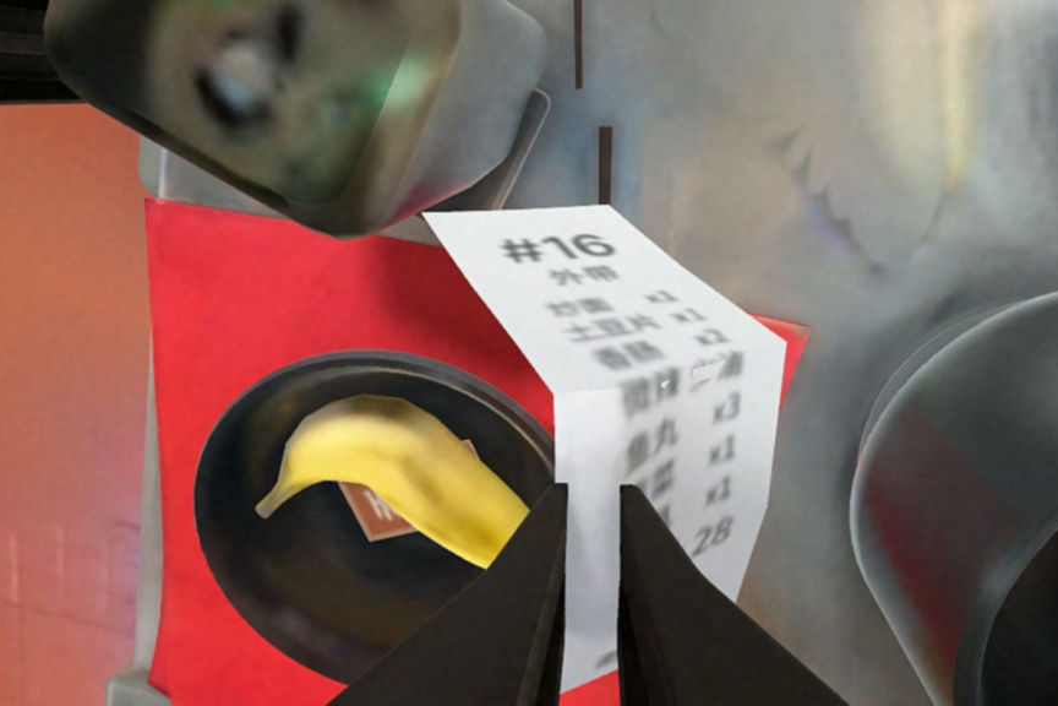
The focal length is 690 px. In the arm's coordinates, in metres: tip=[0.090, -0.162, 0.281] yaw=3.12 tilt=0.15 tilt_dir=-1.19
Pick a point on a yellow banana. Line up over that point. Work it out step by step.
Yellow banana: at (452, 514)
Going straight down, the gripper lands at: (624, 237)
Error right in the image ≈ -0.081 m
Error up in the image ≈ -0.138 m
Image right, in the arm's axes = (cos(yaw), sin(yaw)) = (cos(3.12), sin(3.12)) = (-1.000, 0.022)
Image up, in the arm's axes = (-sin(yaw), cos(yaw)) = (-0.022, -1.000)
Move = error right · image right + error up · image up = -0.081 · (-1.000, 0.022) + (-0.138) · (-0.022, -1.000) = (0.084, 0.136) m
New position = tip + move = (0.090, -0.162) + (0.084, 0.136) = (0.174, -0.026) m
Distance to move = √(0.084² + 0.136²) = 0.160 m
Lined up already (within 0.02 m)? 0.160 ≥ 0.02, so no
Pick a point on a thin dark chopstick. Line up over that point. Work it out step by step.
Thin dark chopstick: at (601, 130)
Going straight down, the gripper lands at: (624, 237)
Error right in the image ≈ -0.012 m
Error up in the image ≈ 0.050 m
Image right, in the arm's axes = (cos(yaw), sin(yaw)) = (cos(3.12), sin(3.12)) = (-1.000, 0.022)
Image up, in the arm's axes = (-sin(yaw), cos(yaw)) = (-0.022, -1.000)
Move = error right · image right + error up · image up = -0.012 · (-1.000, 0.022) + 0.050 · (-0.022, -1.000) = (0.011, -0.050) m
New position = tip + move = (0.090, -0.162) + (0.011, -0.050) = (0.101, -0.212) m
Distance to move = √(0.011² + (-0.050)²) = 0.051 m
Lined up already (within 0.02 m)? 0.051 ≥ 0.02, so no
